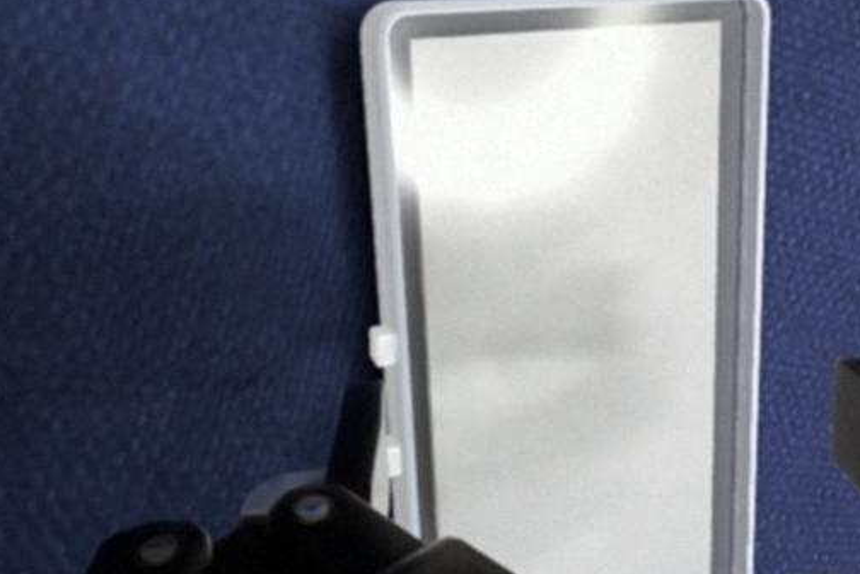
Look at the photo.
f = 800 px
* **nearest fingertip candidate the point at (x=12, y=77) vs the point at (x=190, y=231):** the point at (x=190, y=231)
